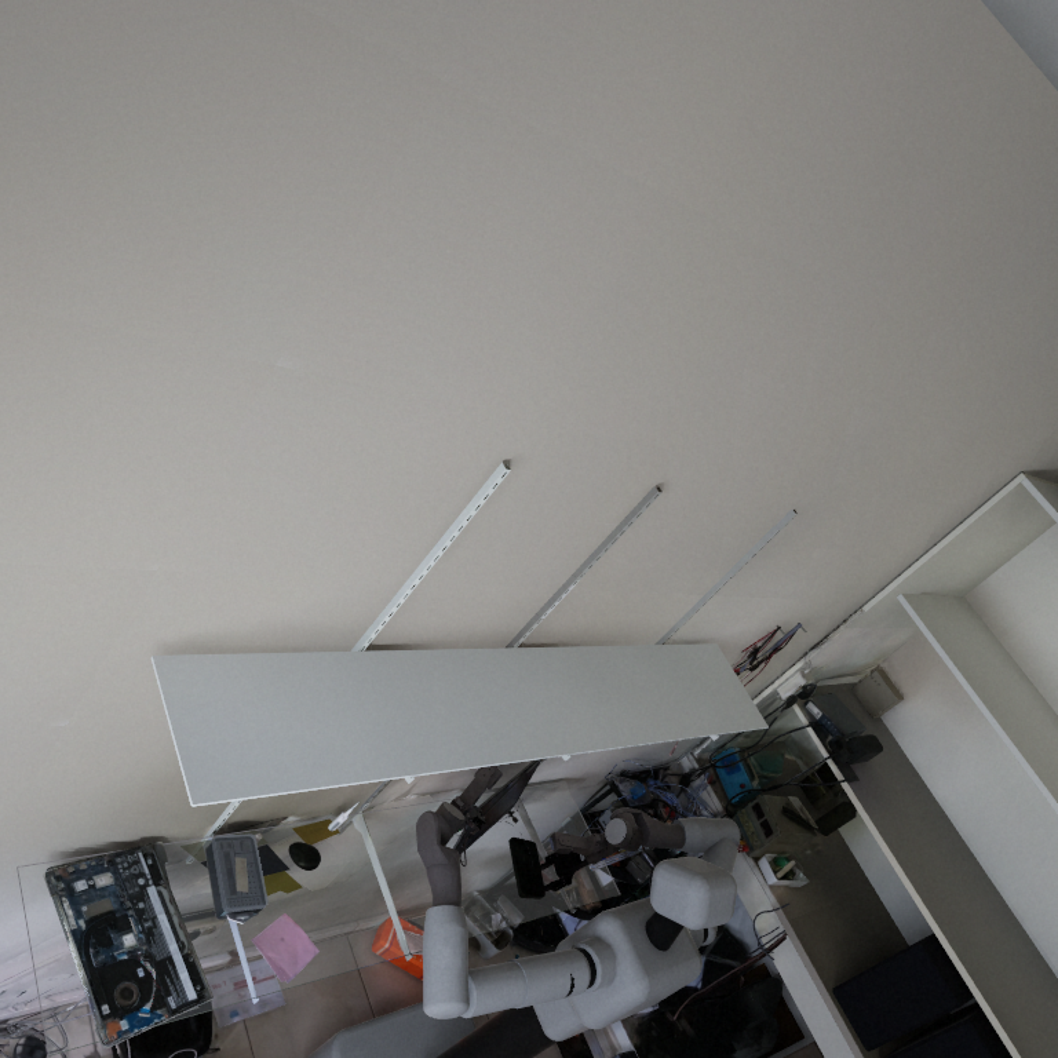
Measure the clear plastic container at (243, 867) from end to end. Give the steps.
Real span ≈ 17.8 cm
Edge pixels: (229, 835), (244, 922)
Span in pixels = √((244 - 229)² + (922 - 835)²) = 88 px
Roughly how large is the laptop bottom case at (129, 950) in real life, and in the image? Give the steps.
Real span ≈ 33.2 cm
Edge pixels: (93, 858), (158, 1024)
Span in pixels = √((158 - 93)² + (1024 - 858)²) = 178 px
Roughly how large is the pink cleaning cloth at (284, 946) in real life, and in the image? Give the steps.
Real span ≈ 11.2 cm
Edge pixels: (268, 926), (303, 969)
Span in pixels = √((303 - 268)² + (969 - 926)²) = 55 px
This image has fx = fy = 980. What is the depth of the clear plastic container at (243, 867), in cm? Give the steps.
Depth = focal length × real span / span in pixels = 980 × 17.8 / 88 = 198.2 cm
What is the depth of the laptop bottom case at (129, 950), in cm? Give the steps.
Depth = focal length × real span / span in pixels = 980 × 33.2 / 178 = 182.8 cm
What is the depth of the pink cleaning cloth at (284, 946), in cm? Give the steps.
Depth = focal length × real span / span in pixels = 980 × 11.2 / 55 = 199.6 cm
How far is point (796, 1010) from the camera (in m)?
3.472
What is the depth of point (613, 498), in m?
1.764
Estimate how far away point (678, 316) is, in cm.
144.2
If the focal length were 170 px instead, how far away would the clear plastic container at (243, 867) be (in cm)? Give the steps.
Depth = focal length × real span / span in pixels = 170 × 17.8 / 88 = 34.4 cm
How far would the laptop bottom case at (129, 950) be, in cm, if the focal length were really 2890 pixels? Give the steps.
Depth = focal length × real span / span in pixels = 2890 × 33.2 / 178 = 539.0 cm
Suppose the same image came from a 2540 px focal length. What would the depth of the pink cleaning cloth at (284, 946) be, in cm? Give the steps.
Depth = focal length × real span / span in pixels = 2540 × 11.2 / 55 = 517.2 cm
